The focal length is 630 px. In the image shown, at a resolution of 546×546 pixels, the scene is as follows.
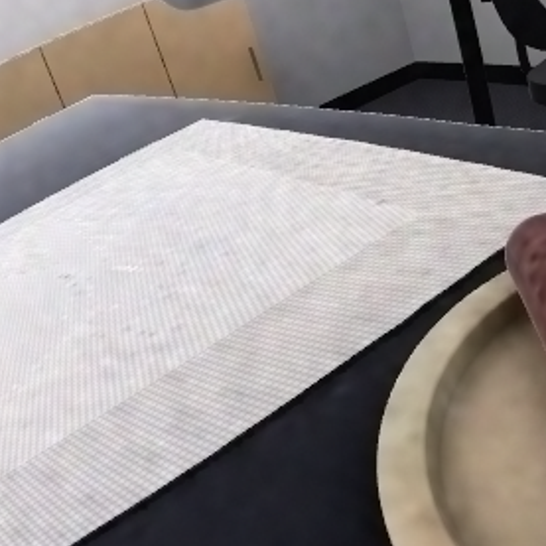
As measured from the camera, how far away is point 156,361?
19.5cm

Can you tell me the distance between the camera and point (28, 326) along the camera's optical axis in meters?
0.25

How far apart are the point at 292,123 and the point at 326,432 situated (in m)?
0.27

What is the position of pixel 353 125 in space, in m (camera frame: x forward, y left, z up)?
(0.340, -0.044, 0.082)

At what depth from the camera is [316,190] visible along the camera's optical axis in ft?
0.89

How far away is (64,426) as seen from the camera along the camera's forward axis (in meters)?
0.18

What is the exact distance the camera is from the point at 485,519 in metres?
0.10

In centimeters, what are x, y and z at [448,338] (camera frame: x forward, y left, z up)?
(13.8, -3.9, -1.5)

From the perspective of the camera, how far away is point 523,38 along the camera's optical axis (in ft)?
4.21

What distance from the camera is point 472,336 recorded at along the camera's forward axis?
138mm

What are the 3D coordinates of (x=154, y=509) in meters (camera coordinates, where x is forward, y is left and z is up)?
(0.142, 0.029, -0.056)

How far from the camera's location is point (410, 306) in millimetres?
177

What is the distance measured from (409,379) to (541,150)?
0.16m

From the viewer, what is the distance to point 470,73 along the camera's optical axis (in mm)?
606
